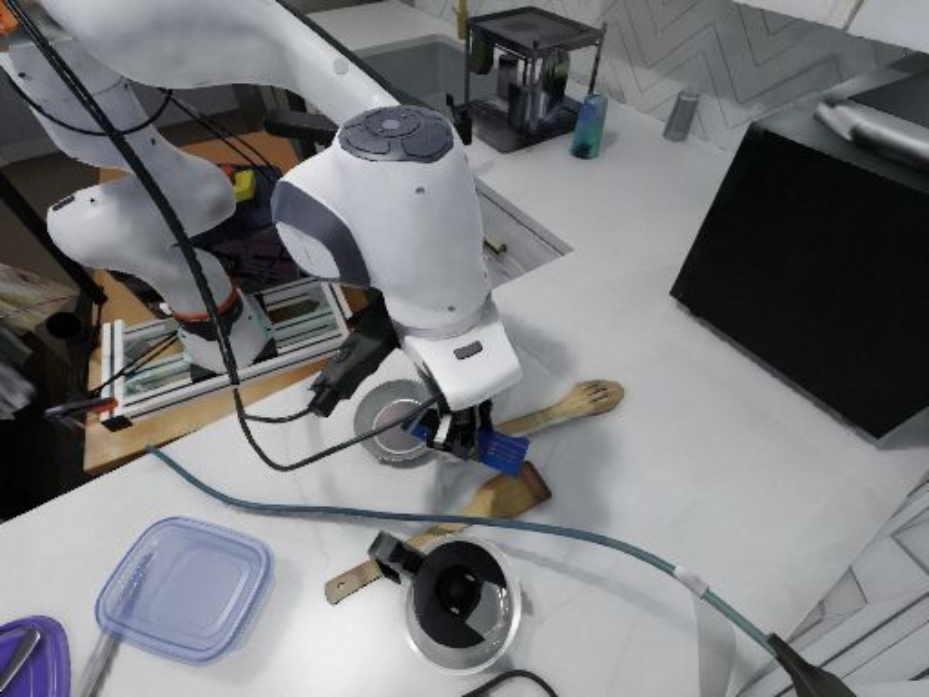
(1) How much distance separates the camera from the blue container lid near (153,608)? [cm] No need to be exact.
Solution: about 45 cm
(2) How far should the jaws open to grab the coffee carafe? [cm] No need to be exact.
Solution: about 12 cm
(3) I'm wondering how far the coffee carafe near (474,621) is from the blue cable near (719,668). [cm] No need to be exact.
Solution: about 24 cm
(4) Report the depth value at the coffee carafe. [cm] No need to be exact.
Solution: about 49 cm
(5) For this image, determine the depth of the blue cable. [cm] No need to be exact.
Solution: about 36 cm
